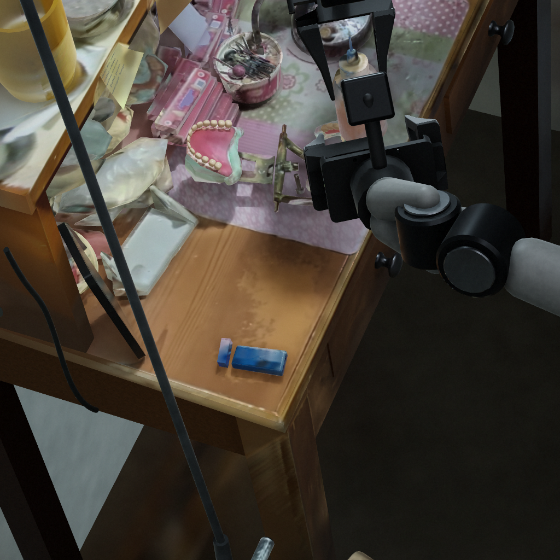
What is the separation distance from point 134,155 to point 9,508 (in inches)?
21.95

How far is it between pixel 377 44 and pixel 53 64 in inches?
19.28

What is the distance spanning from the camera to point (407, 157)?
6.664 ft

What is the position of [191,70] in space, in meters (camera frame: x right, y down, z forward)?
(-0.092, -0.218, 2.336)

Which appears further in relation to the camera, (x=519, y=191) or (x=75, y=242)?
(x=519, y=191)

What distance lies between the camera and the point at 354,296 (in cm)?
226.2

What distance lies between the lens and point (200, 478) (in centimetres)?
219.4

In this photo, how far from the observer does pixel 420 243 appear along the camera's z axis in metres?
1.94

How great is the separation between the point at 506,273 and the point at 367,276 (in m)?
0.41

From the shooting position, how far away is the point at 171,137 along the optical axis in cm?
230.2

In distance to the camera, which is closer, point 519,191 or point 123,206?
point 123,206

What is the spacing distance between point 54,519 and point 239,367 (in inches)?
23.85

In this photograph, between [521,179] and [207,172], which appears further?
[521,179]

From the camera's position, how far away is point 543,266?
1881 mm

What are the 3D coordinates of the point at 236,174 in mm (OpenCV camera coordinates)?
(-44, -106, 2251)

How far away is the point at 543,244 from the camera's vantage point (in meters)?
1.89

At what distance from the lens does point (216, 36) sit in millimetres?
2388

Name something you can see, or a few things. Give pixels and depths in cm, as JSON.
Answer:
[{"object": "dental articulator", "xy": [204, 165], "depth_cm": 224.6}, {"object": "white rectangular tray", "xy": [145, 241], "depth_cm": 226.4}, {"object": "blue rectangular block", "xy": [274, 361], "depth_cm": 216.6}]
